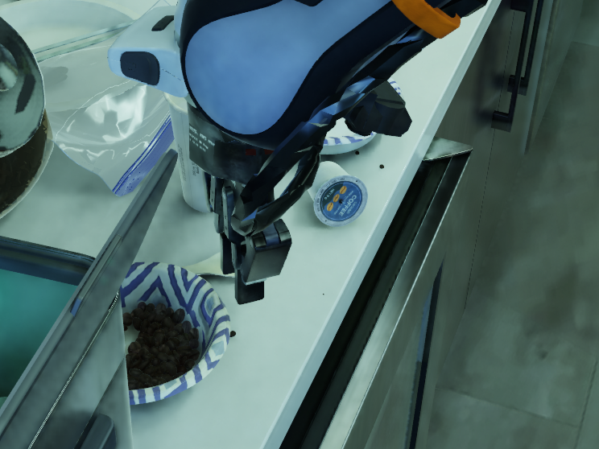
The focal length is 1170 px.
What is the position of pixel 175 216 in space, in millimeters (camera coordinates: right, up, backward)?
(-110, 7, -1043)

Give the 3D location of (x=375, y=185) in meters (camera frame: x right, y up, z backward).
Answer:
(0.071, 0.036, -1.087)

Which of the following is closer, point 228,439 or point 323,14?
point 323,14

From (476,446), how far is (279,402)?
1146mm

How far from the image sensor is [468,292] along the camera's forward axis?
2.045 m

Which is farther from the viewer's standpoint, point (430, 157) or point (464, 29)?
point (464, 29)

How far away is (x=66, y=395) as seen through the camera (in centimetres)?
59.8

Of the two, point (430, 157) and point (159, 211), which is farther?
point (430, 157)

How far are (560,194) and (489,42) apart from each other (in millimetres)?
1046

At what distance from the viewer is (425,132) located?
1164 millimetres

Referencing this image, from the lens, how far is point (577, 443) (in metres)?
1.966

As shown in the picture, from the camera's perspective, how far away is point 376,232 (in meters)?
1.050

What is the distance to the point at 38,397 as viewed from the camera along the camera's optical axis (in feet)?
1.637

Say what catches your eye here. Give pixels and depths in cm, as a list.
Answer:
- coffee pod (345, 199): 102.7 cm

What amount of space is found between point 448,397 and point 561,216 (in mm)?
588

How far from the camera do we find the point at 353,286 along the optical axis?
3.312 feet

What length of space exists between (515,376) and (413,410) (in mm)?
768

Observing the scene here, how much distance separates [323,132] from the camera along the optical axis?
1.831ft
